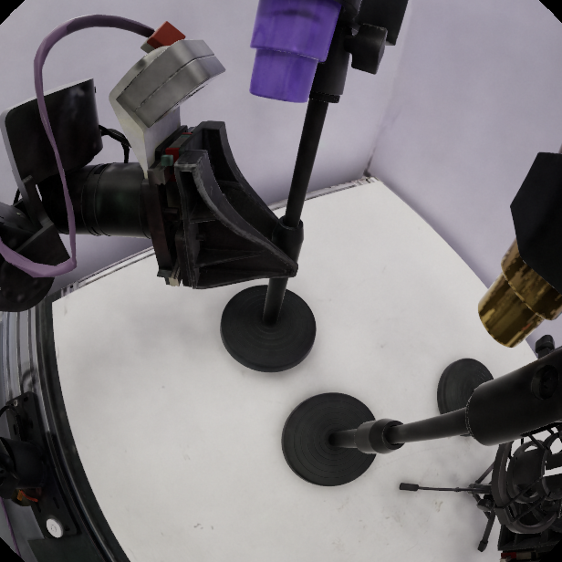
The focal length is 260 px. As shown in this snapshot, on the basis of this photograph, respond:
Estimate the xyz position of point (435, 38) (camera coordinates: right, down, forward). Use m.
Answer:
(0.273, -0.429, 0.262)

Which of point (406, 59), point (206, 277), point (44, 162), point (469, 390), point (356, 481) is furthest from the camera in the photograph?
point (406, 59)

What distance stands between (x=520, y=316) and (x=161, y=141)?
0.184 metres

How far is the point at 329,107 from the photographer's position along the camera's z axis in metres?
0.397

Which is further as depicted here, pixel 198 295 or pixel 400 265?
pixel 400 265

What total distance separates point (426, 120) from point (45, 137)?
21.92 inches

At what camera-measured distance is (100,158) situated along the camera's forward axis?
266 millimetres

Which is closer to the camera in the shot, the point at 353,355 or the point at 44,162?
the point at 44,162

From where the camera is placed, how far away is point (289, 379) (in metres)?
0.293

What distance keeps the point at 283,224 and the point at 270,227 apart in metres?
0.023

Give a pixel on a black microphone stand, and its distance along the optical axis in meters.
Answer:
(498, 469), 0.094 meters

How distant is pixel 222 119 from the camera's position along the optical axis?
0.327 meters

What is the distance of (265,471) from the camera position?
229 mm

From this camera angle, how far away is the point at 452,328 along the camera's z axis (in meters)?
0.348

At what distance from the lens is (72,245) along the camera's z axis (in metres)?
0.104

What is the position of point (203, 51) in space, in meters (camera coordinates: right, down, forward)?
(-0.037, -0.109, 0.087)

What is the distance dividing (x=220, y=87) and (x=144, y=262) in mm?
281

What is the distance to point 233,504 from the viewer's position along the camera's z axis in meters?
0.203

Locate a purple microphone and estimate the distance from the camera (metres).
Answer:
(286,57), 0.071 metres
